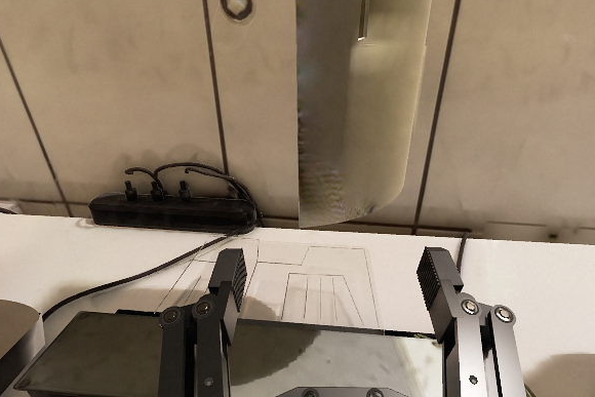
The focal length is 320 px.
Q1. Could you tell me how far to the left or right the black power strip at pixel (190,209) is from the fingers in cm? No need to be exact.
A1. That's 21 cm left.

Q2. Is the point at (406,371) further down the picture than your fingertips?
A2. Yes.

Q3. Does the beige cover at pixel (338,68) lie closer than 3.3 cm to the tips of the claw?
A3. no

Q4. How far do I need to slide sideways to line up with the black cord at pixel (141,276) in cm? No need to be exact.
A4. About 24 cm left.

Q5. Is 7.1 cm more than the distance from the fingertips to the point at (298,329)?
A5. no

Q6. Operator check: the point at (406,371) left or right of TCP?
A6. Confirmed: right.

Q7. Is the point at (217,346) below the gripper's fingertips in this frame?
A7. Yes.

